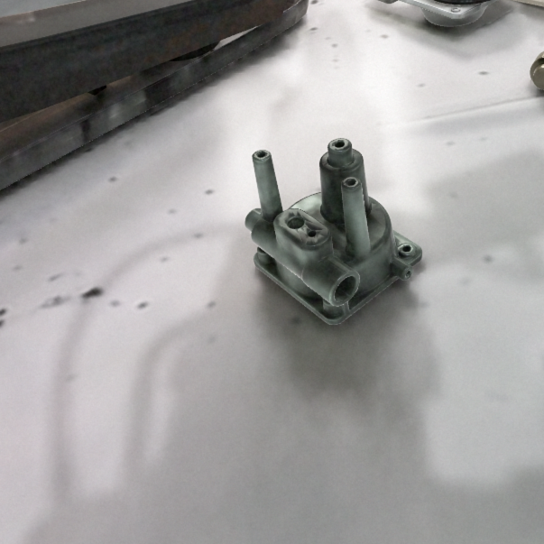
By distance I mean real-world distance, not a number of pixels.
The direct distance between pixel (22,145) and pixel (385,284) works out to 0.175 m.
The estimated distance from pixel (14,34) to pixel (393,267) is 0.155 m.
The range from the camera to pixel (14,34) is 0.226 m.
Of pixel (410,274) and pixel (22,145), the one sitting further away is pixel (22,145).
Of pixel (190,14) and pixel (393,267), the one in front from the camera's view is pixel (393,267).
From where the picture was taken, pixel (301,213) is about 0.186 m away.
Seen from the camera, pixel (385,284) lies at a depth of 0.193 m.
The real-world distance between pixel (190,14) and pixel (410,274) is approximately 0.144 m.
